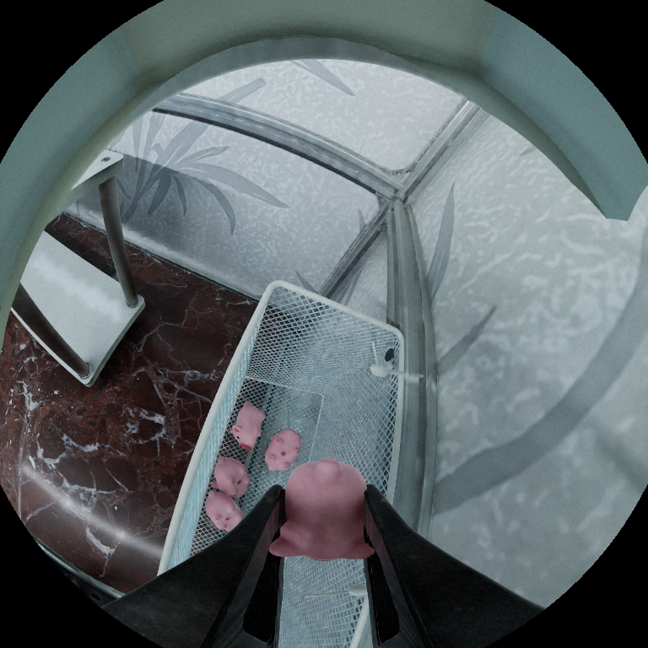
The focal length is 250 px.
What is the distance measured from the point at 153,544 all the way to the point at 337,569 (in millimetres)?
386

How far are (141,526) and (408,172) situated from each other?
0.70 m

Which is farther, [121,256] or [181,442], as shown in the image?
[181,442]

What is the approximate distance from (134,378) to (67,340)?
15.5 centimetres

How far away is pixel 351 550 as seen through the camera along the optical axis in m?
0.06

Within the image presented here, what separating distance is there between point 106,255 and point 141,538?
2.033 feet

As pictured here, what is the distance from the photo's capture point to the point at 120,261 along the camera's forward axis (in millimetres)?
271

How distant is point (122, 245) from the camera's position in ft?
0.84

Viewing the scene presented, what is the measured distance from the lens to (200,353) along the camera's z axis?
1.485 ft

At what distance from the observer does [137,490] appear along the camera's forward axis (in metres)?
0.27

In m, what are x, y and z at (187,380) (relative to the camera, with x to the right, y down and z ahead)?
(-0.258, 0.108, 0.415)

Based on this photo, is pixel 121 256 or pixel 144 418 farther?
pixel 144 418

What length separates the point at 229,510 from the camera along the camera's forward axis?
167 mm

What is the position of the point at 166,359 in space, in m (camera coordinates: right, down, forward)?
(-0.305, 0.070, 0.413)

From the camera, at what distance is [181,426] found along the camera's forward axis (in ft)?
1.21

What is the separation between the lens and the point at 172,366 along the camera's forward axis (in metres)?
0.41

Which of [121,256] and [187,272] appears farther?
[187,272]
